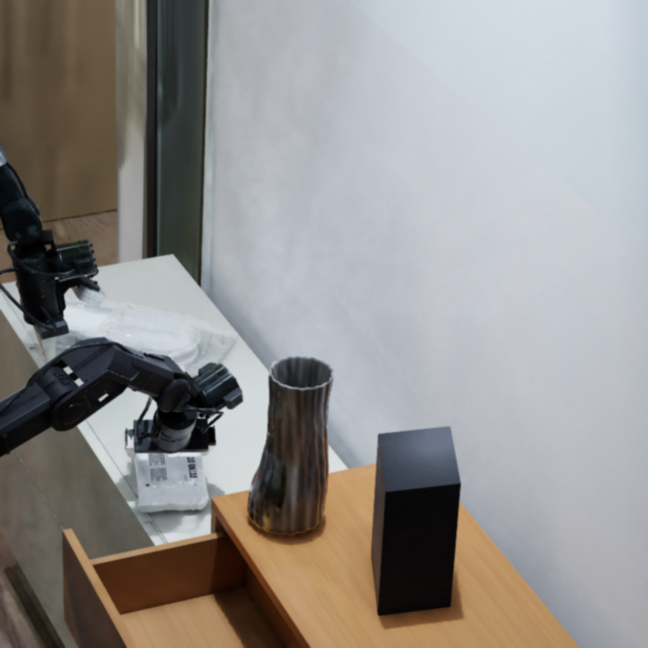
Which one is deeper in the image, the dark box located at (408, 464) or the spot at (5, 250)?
the spot at (5, 250)

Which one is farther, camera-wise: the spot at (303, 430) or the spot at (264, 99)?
the spot at (264, 99)

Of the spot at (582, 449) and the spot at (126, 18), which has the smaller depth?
the spot at (582, 449)

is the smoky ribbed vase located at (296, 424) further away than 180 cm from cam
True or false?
true

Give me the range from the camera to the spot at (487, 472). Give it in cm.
about 305 cm

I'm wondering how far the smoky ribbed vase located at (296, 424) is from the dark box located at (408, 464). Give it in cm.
about 17 cm

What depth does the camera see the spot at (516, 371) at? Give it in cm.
about 292 cm

